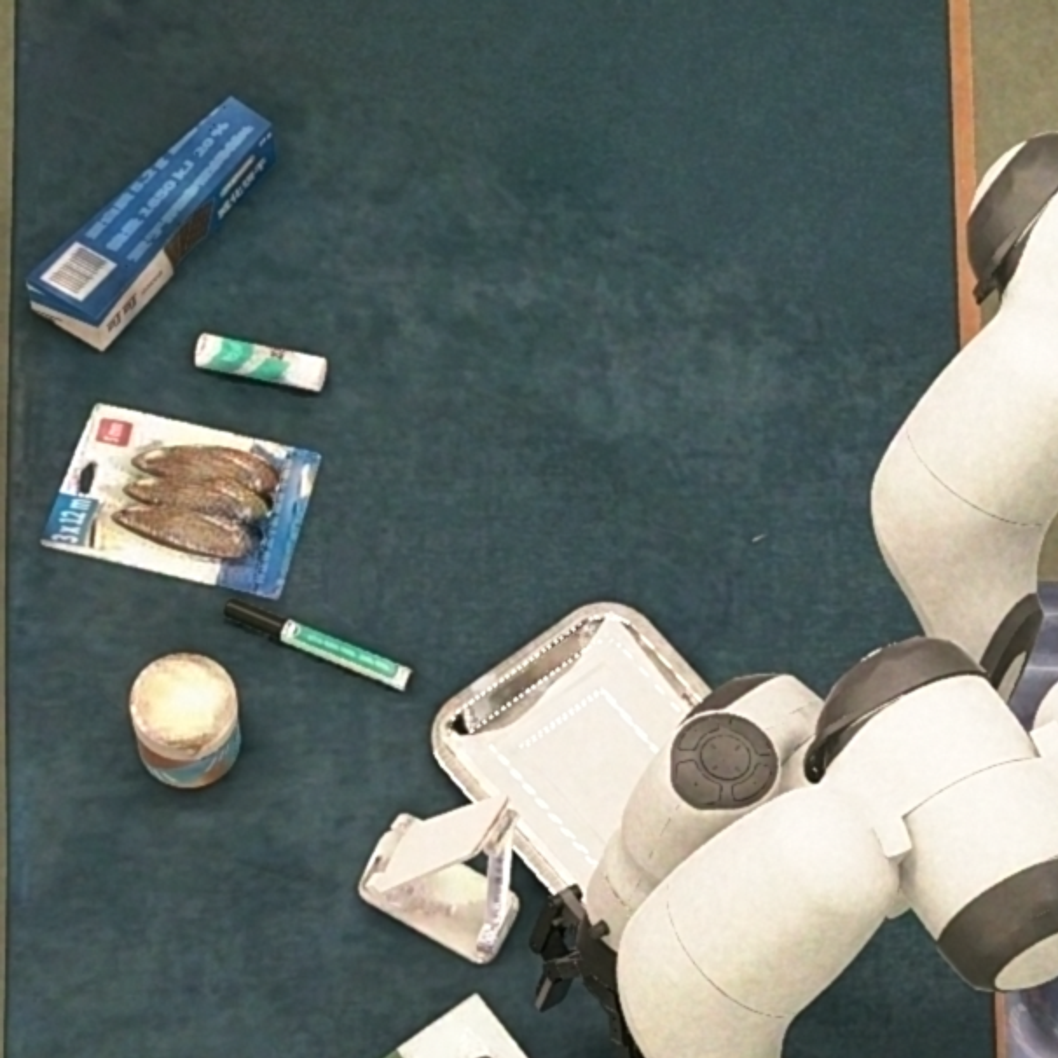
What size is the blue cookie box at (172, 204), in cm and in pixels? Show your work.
Actual size ≈ 22.0 cm
Edge pixels: (55, 322), (260, 117)
Size in the image = sqrt((260 - 55)^2 + (322 - 117)^2) = 290 px
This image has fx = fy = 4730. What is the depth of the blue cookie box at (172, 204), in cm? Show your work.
Distance from the camera = focal length * actual size / size in the image = 4730 * 22.0 / 290 = 358.8 cm
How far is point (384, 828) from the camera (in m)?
3.341
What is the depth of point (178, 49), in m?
3.633
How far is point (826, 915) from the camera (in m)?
2.684
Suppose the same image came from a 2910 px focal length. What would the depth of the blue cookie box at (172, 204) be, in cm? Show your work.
Distance from the camera = focal length * actual size / size in the image = 2910 * 22.0 / 290 = 220.8 cm
